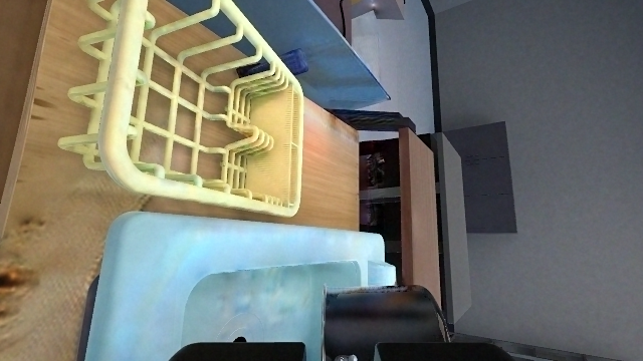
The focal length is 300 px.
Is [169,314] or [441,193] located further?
[441,193]

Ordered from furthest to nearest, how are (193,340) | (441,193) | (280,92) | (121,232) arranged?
(441,193) > (280,92) > (193,340) > (121,232)

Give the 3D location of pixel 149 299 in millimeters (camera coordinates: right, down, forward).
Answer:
(-68, 47, 119)

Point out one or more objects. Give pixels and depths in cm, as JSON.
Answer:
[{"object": "yellow dish rack", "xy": [278, 142], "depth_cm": 27.0}]

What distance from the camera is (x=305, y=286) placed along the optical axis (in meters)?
0.287

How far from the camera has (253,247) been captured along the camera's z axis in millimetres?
167

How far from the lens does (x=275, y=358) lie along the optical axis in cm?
4.3

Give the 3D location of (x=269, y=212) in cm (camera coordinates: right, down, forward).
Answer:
(-3.9, 2.4, 22.6)

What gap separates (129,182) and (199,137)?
0.115m

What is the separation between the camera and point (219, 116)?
243 mm

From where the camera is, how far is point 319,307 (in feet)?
0.930

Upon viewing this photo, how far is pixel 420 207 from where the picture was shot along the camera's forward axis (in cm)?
46.3

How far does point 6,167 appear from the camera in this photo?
0.155 meters

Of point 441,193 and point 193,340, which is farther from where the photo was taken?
point 441,193

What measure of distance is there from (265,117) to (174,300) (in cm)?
18.5

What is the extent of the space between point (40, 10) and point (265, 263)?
0.194 meters

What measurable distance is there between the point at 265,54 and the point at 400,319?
208 mm

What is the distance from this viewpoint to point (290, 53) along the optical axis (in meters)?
0.288
